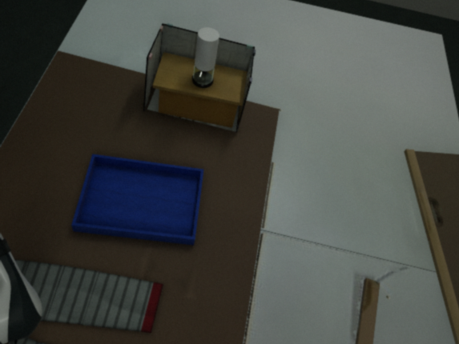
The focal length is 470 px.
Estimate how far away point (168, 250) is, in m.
1.253
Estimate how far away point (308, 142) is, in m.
1.555
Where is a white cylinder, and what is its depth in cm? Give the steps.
Pixel: (207, 46)
Endpoints: (195, 56), (216, 59)
Size in pixels = sqrt((216 - 195)^2 + (59 - 56)^2) = 21 px
True size ≈ 5.9 cm
Distance from the camera = focal length * true size / size in pixels = 470 * 5.9 / 21 = 132.0 cm
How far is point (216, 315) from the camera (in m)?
1.181
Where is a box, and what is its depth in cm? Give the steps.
Pixel: (116, 202)
Endpoints: (80, 192), (199, 207)
Size in pixels = sqrt((199 - 80)^2 + (207 - 192)^2) = 120 px
True size ≈ 32.3 cm
Distance from the camera = focal length * true size / size in pixels = 470 * 32.3 / 120 = 126.5 cm
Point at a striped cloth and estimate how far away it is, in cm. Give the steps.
Pixel: (111, 303)
Endpoints: (82, 324), (89, 269)
Size in pixels = sqrt((89 - 82)^2 + (324 - 269)^2) = 55 px
True size ≈ 13.1 cm
Distance from the camera = focal length * true size / size in pixels = 470 * 13.1 / 55 = 111.9 cm
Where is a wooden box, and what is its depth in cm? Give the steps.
Pixel: (174, 107)
Endpoints: (158, 100), (235, 116)
Size in pixels = sqrt((235 - 158)^2 + (116 - 100)^2) = 79 px
True size ≈ 24.3 cm
Distance from the camera = focal length * true size / size in pixels = 470 * 24.3 / 79 = 144.6 cm
